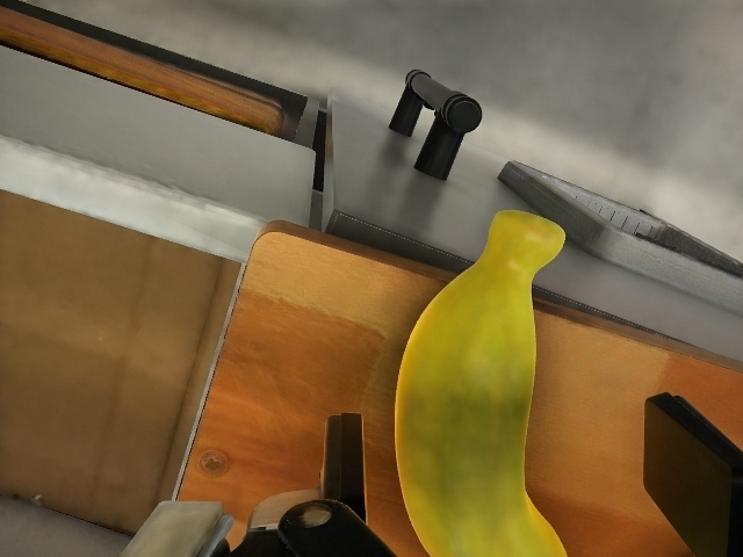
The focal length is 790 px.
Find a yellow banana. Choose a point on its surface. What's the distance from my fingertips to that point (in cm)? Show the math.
Where the fingertips would meet: pixel (500, 433), depth ≈ 17.0 cm
Yellow banana: pixel (461, 335), depth ≈ 16.3 cm
Forward = object depth - fingertip depth = 16.3 - 17.0 = -0.7 cm
Right of the fingertips ≈ -0.9 cm
Down from the fingertips ≈ -2.1 cm
Distance = √(forward² + right² + down²) = √((-0.7)² + (-0.9)² + (-2.1)²) = 2.4 cm
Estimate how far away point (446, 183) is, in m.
0.337
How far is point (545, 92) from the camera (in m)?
0.735
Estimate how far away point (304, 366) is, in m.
0.192
